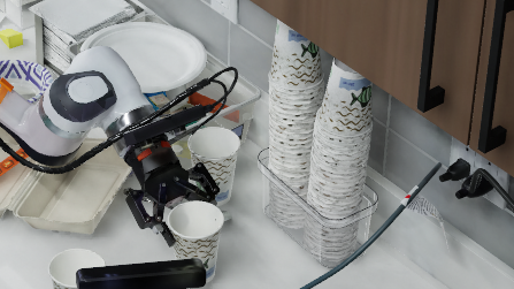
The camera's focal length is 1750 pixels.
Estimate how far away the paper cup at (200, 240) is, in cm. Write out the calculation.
Actual size ~ 7.3 cm
Opposite edges: (173, 236), (218, 244)
Size in the image = sqrt((218 - 173)**2 + (244 - 236)**2) = 46 px
Distance = focal length * actual size / size in the image = 1750 * 7.3 / 46 = 277.7 cm
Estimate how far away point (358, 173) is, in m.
2.741
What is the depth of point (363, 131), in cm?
268.9
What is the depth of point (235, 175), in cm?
303.6
